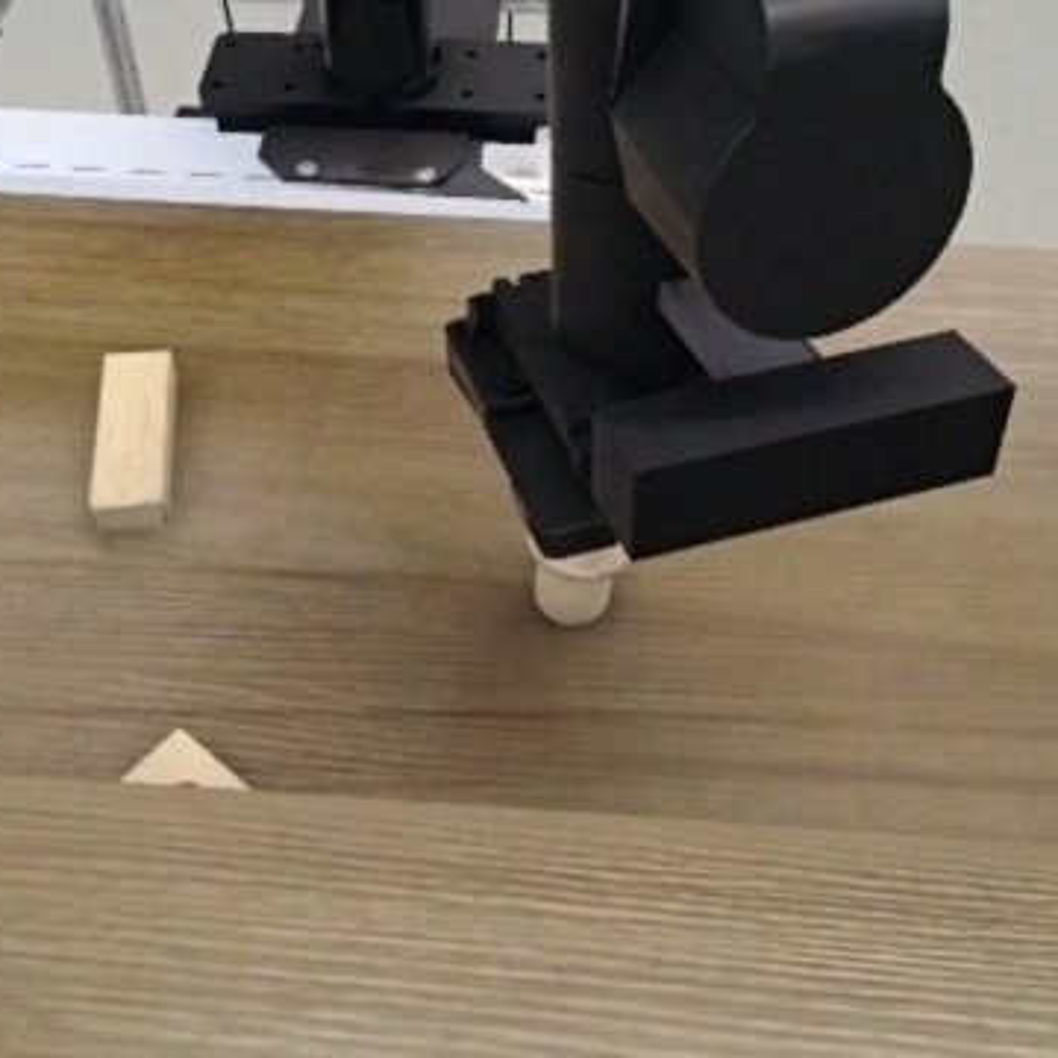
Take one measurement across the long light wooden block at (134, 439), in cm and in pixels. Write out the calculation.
Physical span ≈ 3.4 cm
Edges: (94, 437), (173, 441)
Span in pixels = √((173 − 94)² + (441 − 437)²) = 79 px
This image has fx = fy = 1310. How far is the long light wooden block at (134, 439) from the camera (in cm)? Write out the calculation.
Distance from the camera = focal length × physical span / span in pixels = 1310 × 3.4 / 79 = 56.4 cm
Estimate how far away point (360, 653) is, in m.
0.51
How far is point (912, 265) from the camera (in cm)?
26.5
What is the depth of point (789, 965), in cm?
29.7
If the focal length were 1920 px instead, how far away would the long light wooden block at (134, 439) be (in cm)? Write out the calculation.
Distance from the camera = focal length × physical span / span in pixels = 1920 × 3.4 / 79 = 82.6 cm
